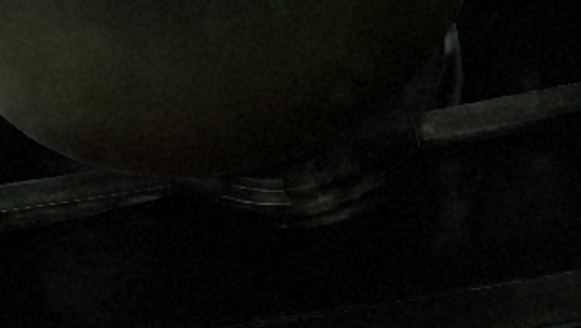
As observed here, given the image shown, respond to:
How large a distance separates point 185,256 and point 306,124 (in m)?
0.099

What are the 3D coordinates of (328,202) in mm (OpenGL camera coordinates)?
(13, -13, -356)

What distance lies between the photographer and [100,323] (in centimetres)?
36.2

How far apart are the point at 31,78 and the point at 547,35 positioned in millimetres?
206

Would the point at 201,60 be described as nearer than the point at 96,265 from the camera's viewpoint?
Yes

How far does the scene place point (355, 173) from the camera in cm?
35.7

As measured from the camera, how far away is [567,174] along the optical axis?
0.362 metres

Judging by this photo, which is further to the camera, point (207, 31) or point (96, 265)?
point (96, 265)

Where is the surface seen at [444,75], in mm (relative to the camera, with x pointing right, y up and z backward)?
(54, 31, -371)

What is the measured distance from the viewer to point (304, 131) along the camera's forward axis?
0.961 feet

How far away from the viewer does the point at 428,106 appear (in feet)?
1.186

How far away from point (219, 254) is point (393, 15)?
0.130 m

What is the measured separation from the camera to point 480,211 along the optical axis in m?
0.361

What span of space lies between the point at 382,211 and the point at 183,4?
0.158 metres

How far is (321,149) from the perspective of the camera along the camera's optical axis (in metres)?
0.356

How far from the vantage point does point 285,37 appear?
24.9cm

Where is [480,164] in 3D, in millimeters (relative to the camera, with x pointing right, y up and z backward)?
(66, 0, -369)

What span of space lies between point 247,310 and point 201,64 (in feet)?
0.426

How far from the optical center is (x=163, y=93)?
0.259 metres

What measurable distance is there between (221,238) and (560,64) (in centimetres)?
13.8
